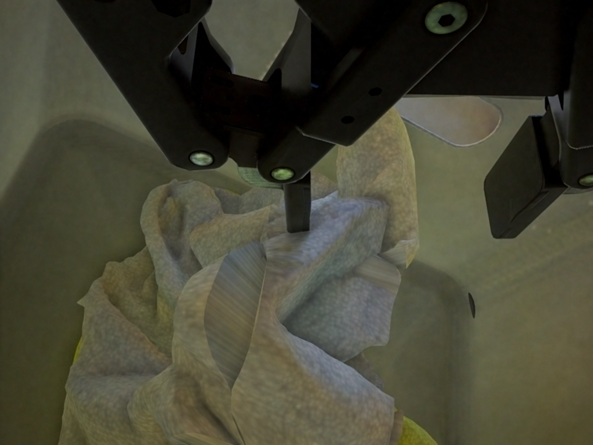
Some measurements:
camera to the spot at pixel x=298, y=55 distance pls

about 11.1 cm

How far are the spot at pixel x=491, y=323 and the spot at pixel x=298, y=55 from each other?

about 26.0 cm

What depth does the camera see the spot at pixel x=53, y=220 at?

about 24.1 cm

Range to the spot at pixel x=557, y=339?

about 27.7 cm

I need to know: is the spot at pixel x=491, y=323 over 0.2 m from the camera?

yes

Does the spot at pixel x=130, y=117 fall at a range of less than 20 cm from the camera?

no

